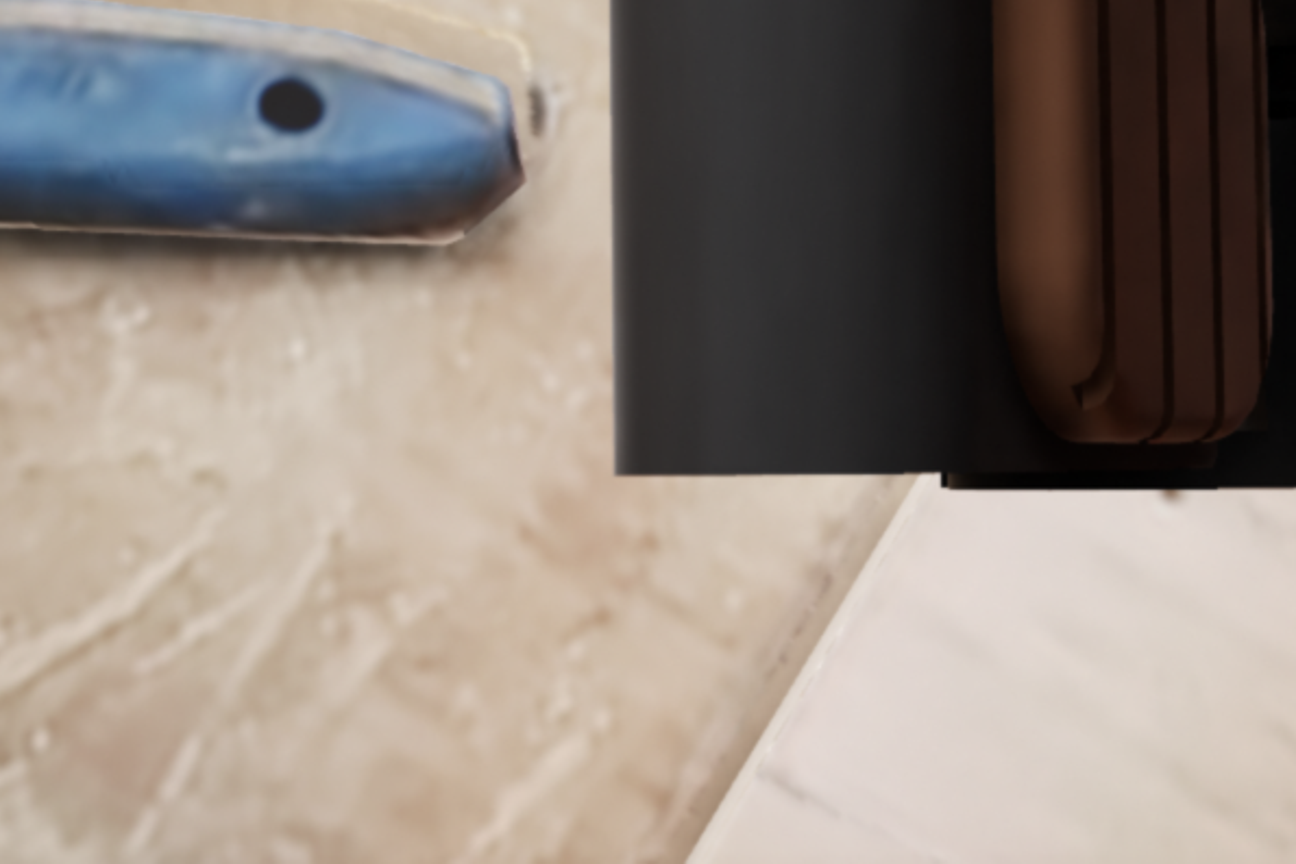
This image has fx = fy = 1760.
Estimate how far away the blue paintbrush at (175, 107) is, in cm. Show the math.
True span ≈ 2.6 cm
Endpoints: (172, 234), (178, 11)
Span in pixels = √((178 − 172)² + (234 − 11)²) = 223 px
Depth = focal length × true span / span in pixels = 1760 × 2.6 / 223 = 20.5 cm
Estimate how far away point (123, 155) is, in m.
0.195
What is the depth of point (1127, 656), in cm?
18.7
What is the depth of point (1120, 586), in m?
0.191
